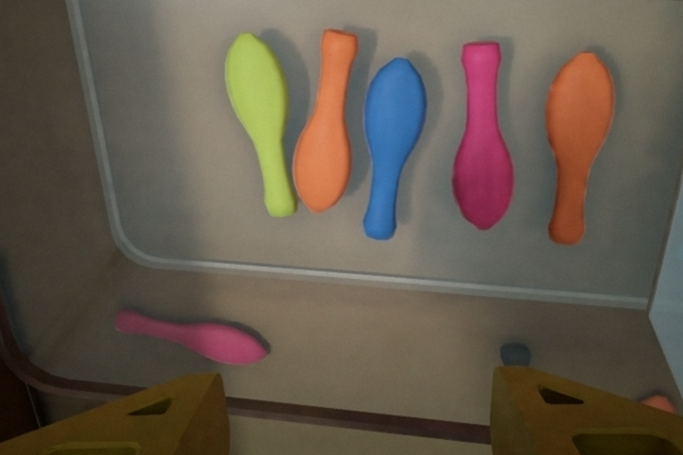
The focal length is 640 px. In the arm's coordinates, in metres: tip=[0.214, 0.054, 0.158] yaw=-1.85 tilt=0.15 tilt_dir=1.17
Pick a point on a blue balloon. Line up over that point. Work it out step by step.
Blue balloon: at (398, 99)
Where the gripper would land: (401, 174)
Gap right in the image ≈ -0.001 m
Gap up in the image ≈ 0.021 m
Image right, in the arm's axes = (cos(yaw), sin(yaw)) = (cos(-1.85), sin(-1.85)) = (-0.276, -0.961)
Image up, in the arm's axes = (-sin(yaw), cos(yaw)) = (0.961, -0.276)
Move = gap right × image right + gap up × image up = -0.001 × (-0.276, -0.961) + 0.021 × (0.961, -0.276) = (0.020, -0.005) m
Target = tip + move = (0.214, 0.054) + (0.020, -0.005) = (0.234, 0.049) m
Length of the move = √(0.020² + (-0.005)²) = 0.021 m
Lined up before moving (within 0.02 m)? 0.021 ≥ 0.02, so no
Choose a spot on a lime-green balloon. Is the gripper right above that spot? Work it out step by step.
Lime-green balloon: at (265, 85)
Where the gripper would land: (401, 174)
Gap right in the image ≈ -0.033 m
Gap up in the image ≈ 0.023 m
Image right, in the arm's axes = (cos(yaw), sin(yaw)) = (cos(-1.85), sin(-1.85)) = (-0.276, -0.961)
Image up, in the arm's axes = (-sin(yaw), cos(yaw)) = (0.961, -0.276)
Move = gap right × image right + gap up × image up = -0.033 × (-0.276, -0.961) + 0.023 × (0.961, -0.276) = (0.031, 0.025) m
Target = tip + move = (0.214, 0.054) + (0.031, 0.025) = (0.245, 0.079) m
Length of the move = √(0.031² + 0.025²) = 0.040 m
Lined up (within 0.02 m)? 0.040 ≥ 0.02, so no
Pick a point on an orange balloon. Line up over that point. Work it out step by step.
Orange balloon: at (585, 107)
Where the gripper would land: (401, 174)
Gap right in the image ≈ 0.042 m
Gap up in the image ≈ 0.019 m
Image right, in the arm's axes = (cos(yaw), sin(yaw)) = (cos(-1.85), sin(-1.85)) = (-0.276, -0.961)
Image up, in the arm's axes = (-sin(yaw), cos(yaw)) = (0.961, -0.276)
Move = gap right × image right + gap up × image up = 0.042 × (-0.276, -0.961) + 0.019 × (0.961, -0.276) = (0.007, -0.046) m
Target = tip + move = (0.214, 0.054) + (0.007, -0.046) = (0.221, 0.008) m
Length of the move = √(0.007² + (-0.046)²) = 0.047 m
Lined up before moving (within 0.02 m)? 0.047 ≥ 0.02, so no
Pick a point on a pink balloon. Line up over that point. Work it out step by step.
Pink balloon: at (491, 157)
Where the gripper would land: (401, 174)
Gap right in the image ≈ 0.022 m
Gap up in the image ≈ 0.006 m
Image right, in the arm's axes = (cos(yaw), sin(yaw)) = (cos(-1.85), sin(-1.85)) = (-0.276, -0.961)
Image up, in the arm's axes = (-sin(yaw), cos(yaw)) = (0.961, -0.276)
Move = gap right × image right + gap up × image up = 0.022 × (-0.276, -0.961) + 0.006 × (0.961, -0.276) = (0.000, -0.023) m
Target = tip + move = (0.214, 0.054) + (0.000, -0.023) = (0.214, 0.031) m
Length of the move = √(0.000² + (-0.023)²) = 0.023 m
Lined up before moving (within 0.02 m)? 0.023 ≥ 0.02, so no
